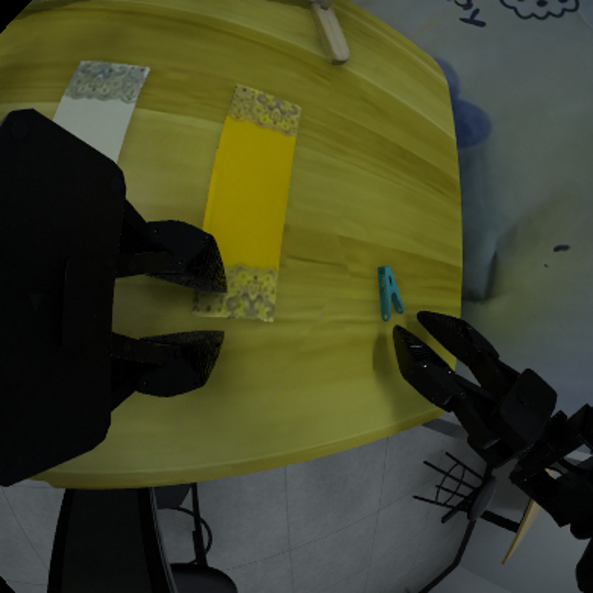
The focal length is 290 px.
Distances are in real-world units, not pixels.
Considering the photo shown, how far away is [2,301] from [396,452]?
5.684 feet

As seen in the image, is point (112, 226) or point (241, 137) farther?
point (241, 137)

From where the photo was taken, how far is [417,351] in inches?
9.41

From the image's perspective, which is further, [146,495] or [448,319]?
[146,495]

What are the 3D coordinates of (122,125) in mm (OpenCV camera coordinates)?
(-139, -133, 174)

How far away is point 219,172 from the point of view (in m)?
0.216

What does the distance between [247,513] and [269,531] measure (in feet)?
0.592

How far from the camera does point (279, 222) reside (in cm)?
24.3

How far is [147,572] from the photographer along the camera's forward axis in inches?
7.31

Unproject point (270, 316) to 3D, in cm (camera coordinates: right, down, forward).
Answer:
(-2.1, 1.6, 24.1)

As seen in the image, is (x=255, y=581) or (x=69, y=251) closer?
(x=69, y=251)

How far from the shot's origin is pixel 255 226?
0.764 ft

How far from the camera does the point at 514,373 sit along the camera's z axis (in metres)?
0.223

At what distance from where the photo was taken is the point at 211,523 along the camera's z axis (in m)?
0.912

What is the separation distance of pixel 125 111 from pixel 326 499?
154.1 centimetres

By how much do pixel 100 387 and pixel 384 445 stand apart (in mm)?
1577

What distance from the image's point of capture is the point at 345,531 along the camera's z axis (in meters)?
1.249
